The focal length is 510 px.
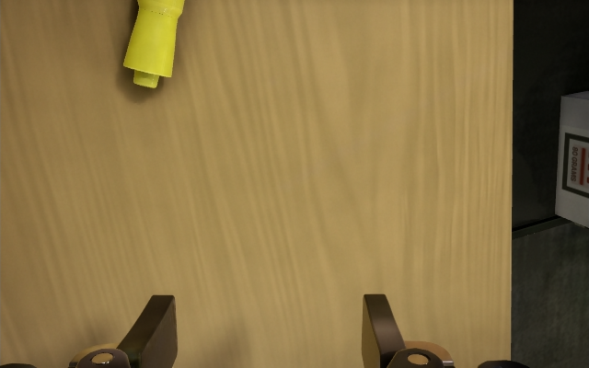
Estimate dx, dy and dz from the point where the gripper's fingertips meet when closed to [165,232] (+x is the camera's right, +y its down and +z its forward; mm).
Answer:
(-50, -24, 57)

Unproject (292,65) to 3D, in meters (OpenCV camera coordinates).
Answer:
(-0.001, -0.053, 0.228)

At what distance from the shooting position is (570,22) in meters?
1.194

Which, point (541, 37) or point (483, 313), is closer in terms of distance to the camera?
point (483, 313)

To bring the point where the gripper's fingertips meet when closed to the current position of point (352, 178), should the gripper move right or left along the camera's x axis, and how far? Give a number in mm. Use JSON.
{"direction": "right", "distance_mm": 38}

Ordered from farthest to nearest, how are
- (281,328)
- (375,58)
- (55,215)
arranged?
(281,328), (375,58), (55,215)

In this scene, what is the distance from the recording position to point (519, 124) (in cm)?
122.9

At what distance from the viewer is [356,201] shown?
258 millimetres

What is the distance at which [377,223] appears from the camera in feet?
0.871

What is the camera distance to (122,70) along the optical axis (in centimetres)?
20.7

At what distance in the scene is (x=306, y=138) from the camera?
0.787ft

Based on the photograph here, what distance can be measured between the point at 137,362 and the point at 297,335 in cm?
14.9

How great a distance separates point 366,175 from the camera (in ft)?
0.839

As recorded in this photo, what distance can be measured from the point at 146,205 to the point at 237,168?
0.044 metres

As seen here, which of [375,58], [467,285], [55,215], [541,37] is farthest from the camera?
[541,37]

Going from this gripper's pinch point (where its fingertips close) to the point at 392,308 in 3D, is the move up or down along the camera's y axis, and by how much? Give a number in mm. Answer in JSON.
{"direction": "down", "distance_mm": 24}

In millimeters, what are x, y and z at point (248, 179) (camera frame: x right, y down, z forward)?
(-22, -2, 236)

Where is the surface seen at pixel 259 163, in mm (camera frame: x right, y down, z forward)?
(-16, -10, 236)

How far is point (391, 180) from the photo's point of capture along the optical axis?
0.261 m

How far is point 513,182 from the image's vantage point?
1272 mm

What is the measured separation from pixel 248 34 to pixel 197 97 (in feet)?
0.114

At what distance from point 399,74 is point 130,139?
5.09 inches

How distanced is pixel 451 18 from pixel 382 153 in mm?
73

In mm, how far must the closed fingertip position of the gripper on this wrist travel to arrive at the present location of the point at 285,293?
87

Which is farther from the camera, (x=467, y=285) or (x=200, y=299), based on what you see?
(x=467, y=285)

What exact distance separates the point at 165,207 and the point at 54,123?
0.057 m
